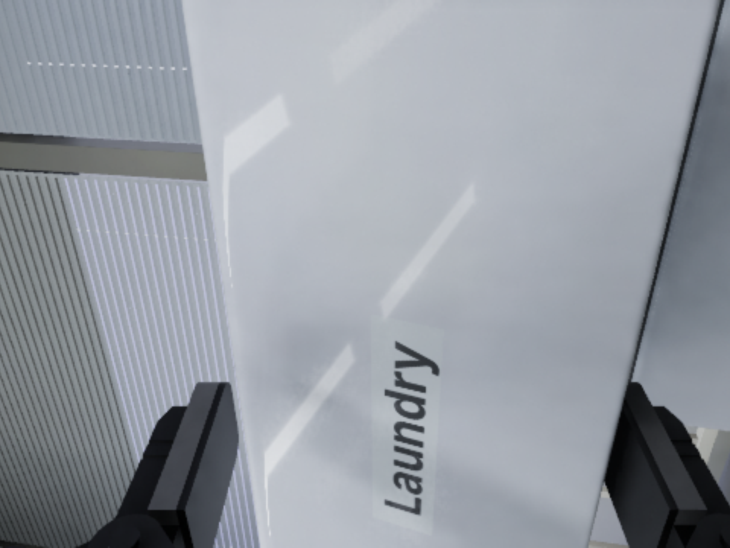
**the spot at [301, 487] further than 390 mm from cam
Return a boolean.**
False

**Along the viewing direction, how far away is the spot at [371, 26], in mm?**
Its depth is about 108 mm.

**Find the depth of the spot at [523, 67]. Use mm.**
Estimated at 101 mm.

**At what distance from the camera does the spot at [355, 198] appear, in mm?**
It's about 125 mm away.

**Looking at this photo, what's the depth of the spot at [644, 37], in mm?**
Estimated at 93 mm.

**What's the spatial distance between the spot at [644, 37] and the spot at [263, 478], in mm?**
Roughly 144 mm.

**Please report how much more distance separates the camera from the spot at [29, 216] than from the spot at [263, 478]. Use mm.**
Around 1512 mm deeper.

**Find the real distance, not the image one, between the spot at [29, 216] and the spot at [371, 26]. Use mm.**
Estimated: 1814 mm.

